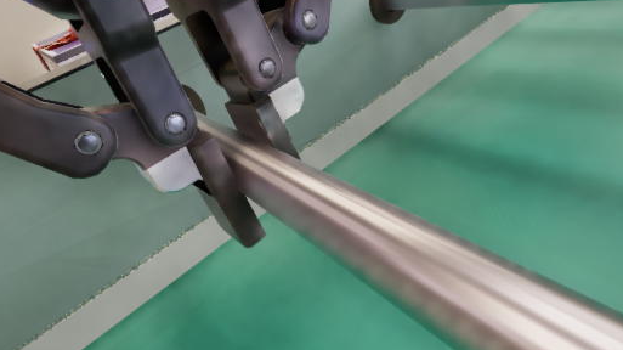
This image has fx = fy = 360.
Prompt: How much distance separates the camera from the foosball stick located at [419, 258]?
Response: About 5.8 cm from the camera.

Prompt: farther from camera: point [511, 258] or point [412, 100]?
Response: Point [412, 100] is the farther one.

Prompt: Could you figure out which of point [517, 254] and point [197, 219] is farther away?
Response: I'd go with point [197, 219].

